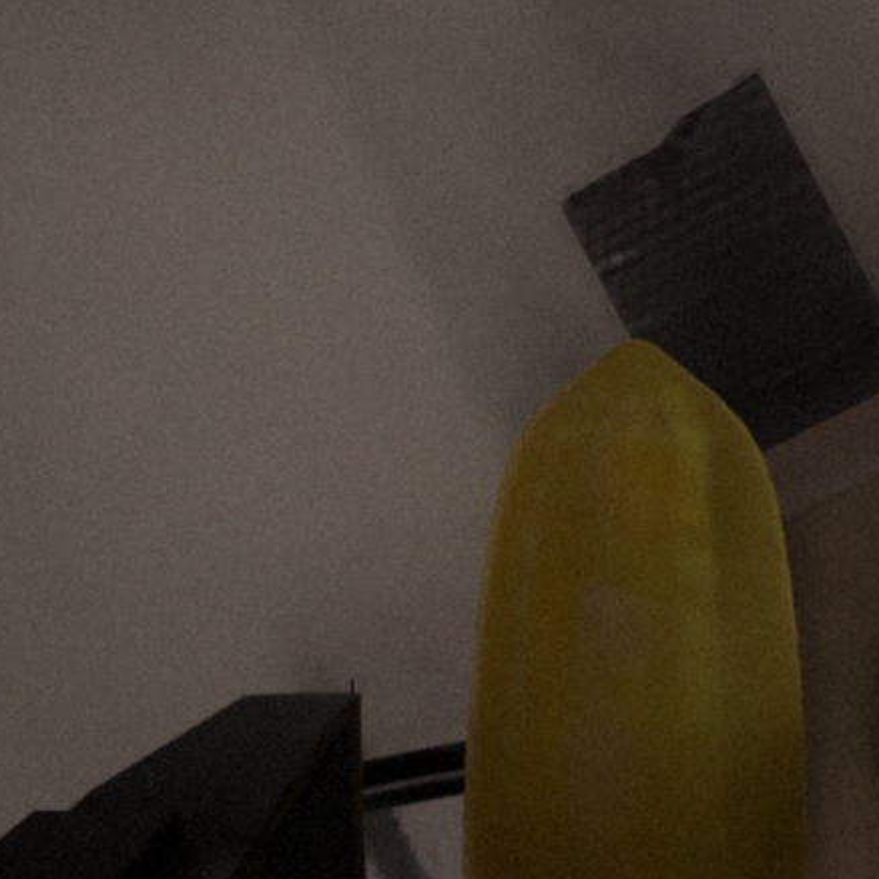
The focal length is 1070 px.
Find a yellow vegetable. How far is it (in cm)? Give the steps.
Location: (647, 544)
Edge pixels: (471, 655), (798, 655)
Apparent size = 798 - 471 = 327 px
Real size: about 2.9 cm
Distance = focal length * real size / apparent size = 1070 * 2.9 / 327 = 9.5 cm
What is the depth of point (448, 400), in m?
0.224
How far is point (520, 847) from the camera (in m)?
0.090
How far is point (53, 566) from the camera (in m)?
0.222
